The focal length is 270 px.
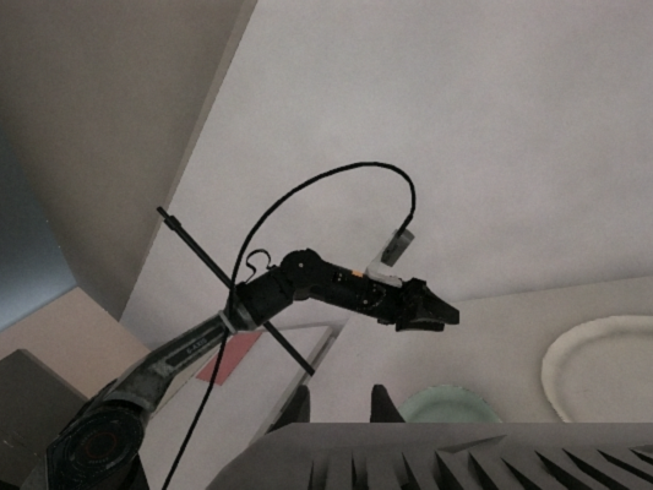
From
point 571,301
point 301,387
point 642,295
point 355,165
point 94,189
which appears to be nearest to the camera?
point 301,387

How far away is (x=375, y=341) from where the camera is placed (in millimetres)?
694

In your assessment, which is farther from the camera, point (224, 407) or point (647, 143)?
point (224, 407)

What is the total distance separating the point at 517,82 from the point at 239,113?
55.1 cm

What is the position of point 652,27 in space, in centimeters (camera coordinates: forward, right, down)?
(25.4, 33.4, -22.2)

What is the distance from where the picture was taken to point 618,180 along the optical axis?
33.3cm

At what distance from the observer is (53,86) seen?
1.09 m

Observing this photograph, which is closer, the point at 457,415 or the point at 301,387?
the point at 301,387

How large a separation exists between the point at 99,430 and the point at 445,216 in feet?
1.79

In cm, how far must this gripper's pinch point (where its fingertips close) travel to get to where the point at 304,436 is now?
12.8

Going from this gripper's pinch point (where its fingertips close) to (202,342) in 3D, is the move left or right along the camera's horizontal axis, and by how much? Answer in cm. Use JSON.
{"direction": "left", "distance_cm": 15.0}

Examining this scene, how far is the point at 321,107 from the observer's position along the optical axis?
0.52m

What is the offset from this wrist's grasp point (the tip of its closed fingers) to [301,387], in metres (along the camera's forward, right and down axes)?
(-0.003, -0.019, -0.011)

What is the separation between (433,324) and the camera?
404mm

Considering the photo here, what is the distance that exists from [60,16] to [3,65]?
759mm

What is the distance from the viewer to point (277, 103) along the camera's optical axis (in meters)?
0.57

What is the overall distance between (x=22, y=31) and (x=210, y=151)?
82.5cm

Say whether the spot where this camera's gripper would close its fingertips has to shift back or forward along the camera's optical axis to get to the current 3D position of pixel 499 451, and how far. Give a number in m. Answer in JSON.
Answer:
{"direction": "back", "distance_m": 0.115}

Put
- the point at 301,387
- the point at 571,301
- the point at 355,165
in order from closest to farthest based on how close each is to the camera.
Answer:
the point at 301,387 < the point at 355,165 < the point at 571,301

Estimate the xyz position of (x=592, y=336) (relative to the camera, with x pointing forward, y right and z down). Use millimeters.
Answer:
(355, 375, 128)

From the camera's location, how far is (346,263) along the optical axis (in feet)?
2.47

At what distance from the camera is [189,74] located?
659 mm

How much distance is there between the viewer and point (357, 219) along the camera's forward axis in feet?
2.08

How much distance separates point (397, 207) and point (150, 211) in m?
1.24

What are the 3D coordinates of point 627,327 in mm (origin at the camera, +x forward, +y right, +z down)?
(332, 401, 109)

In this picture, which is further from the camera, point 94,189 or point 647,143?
point 94,189

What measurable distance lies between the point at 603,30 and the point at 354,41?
305mm
